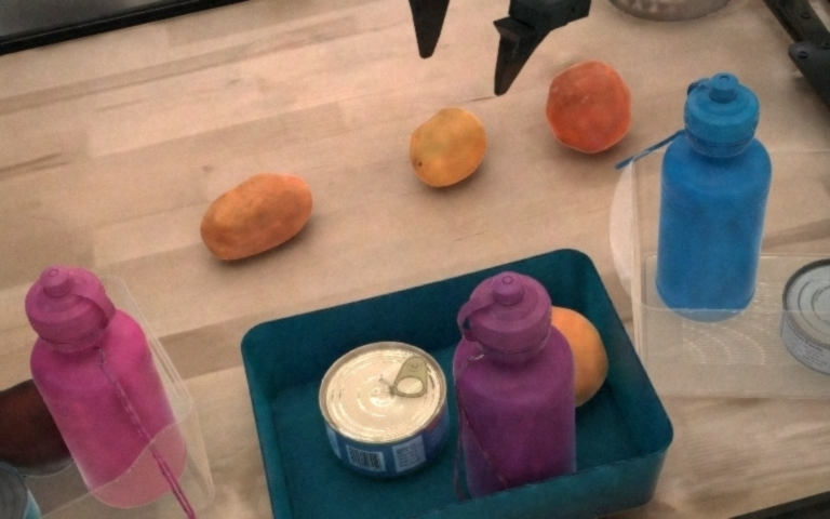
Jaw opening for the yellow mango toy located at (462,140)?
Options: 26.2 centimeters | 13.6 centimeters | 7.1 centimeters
7.1 centimeters
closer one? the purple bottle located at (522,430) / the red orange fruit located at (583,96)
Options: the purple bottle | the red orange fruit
the purple bottle
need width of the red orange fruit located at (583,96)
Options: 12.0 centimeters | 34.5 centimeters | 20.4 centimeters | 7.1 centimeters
7.1 centimeters
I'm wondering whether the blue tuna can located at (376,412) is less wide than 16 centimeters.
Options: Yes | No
Yes
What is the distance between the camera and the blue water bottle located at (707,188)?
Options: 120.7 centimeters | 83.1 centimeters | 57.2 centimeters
83.1 centimeters
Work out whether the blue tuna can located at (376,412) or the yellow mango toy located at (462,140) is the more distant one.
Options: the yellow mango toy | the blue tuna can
the yellow mango toy
